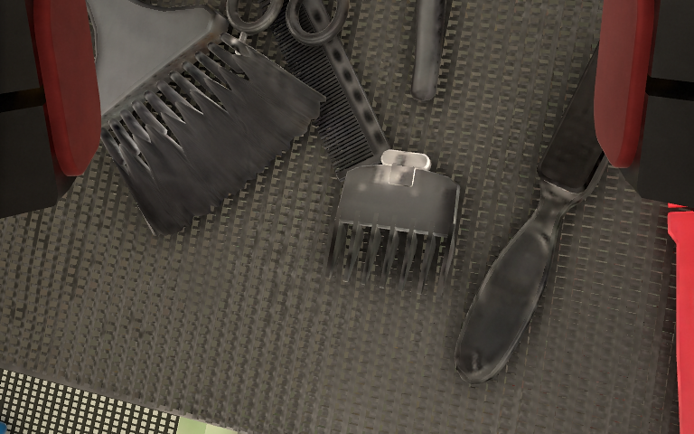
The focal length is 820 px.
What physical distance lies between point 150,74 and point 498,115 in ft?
0.497

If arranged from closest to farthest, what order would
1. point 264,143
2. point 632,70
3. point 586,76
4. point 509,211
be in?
1. point 632,70
2. point 586,76
3. point 509,211
4. point 264,143

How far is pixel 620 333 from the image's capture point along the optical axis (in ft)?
0.995

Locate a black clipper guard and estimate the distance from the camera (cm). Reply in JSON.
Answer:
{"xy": [407, 174], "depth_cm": 32.7}

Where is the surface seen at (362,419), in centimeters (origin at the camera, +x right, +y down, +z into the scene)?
(0.6, 8.1, 32.8)

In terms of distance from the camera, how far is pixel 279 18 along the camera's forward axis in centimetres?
37.1

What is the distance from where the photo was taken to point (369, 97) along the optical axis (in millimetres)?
347

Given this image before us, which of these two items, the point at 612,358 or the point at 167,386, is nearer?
the point at 612,358

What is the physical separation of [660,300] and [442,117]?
0.109 metres

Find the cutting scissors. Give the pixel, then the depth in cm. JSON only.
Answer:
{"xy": [343, 10], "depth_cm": 34.6}

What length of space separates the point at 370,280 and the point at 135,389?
117 millimetres

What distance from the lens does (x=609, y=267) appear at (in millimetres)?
308

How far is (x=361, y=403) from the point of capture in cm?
33.4

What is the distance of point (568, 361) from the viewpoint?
312 mm

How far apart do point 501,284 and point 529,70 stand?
3.46 inches

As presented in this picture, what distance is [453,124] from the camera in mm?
340

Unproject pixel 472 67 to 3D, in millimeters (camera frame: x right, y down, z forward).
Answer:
(51, -61, 336)

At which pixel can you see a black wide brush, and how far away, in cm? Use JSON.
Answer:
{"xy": [152, 32], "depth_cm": 36.5}

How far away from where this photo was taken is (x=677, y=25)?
125 mm

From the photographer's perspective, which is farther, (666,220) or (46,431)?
(46,431)
